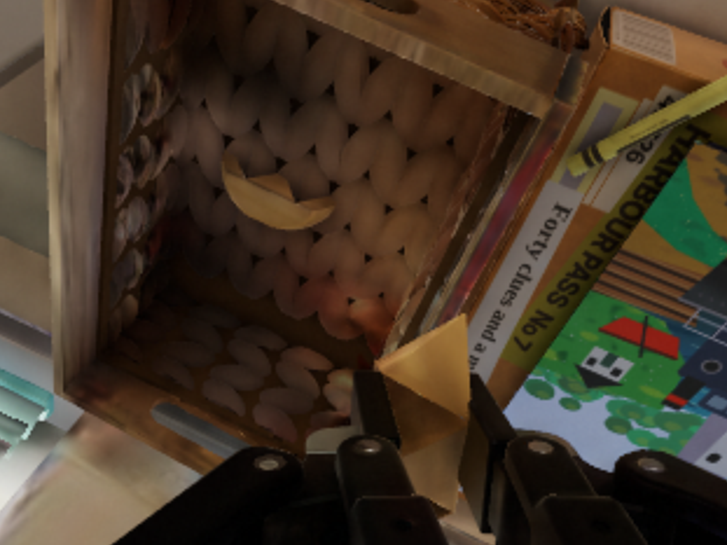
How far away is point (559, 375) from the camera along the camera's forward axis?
13.87 inches

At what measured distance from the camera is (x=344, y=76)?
0.346m

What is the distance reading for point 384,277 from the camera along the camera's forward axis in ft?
1.354

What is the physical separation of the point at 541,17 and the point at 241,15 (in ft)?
0.508

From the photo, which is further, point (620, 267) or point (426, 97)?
point (426, 97)

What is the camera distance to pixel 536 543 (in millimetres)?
107

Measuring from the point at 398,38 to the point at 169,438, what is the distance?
28.5 centimetres

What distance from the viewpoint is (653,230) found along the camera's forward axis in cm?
29.4

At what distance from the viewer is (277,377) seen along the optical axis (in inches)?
17.85

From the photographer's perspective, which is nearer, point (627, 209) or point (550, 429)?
point (627, 209)

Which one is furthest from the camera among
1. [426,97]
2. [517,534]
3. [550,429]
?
[550,429]

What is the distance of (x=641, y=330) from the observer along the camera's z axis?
32.3cm

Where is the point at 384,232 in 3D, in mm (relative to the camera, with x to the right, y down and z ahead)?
(12, -23, 393)

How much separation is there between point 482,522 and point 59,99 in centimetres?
23.6

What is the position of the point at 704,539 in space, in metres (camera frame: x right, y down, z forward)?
(0.060, 0.047, 0.121)

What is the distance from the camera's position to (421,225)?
1.264 ft

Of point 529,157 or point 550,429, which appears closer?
point 529,157

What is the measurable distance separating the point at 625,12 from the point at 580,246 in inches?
3.99

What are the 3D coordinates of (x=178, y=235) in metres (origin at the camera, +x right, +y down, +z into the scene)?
(-0.123, -0.025, 0.443)

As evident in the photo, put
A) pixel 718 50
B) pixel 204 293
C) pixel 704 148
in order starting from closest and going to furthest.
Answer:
pixel 704 148, pixel 718 50, pixel 204 293

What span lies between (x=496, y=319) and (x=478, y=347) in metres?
0.023

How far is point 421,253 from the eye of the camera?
0.395m

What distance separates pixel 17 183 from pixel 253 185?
1.398 feet
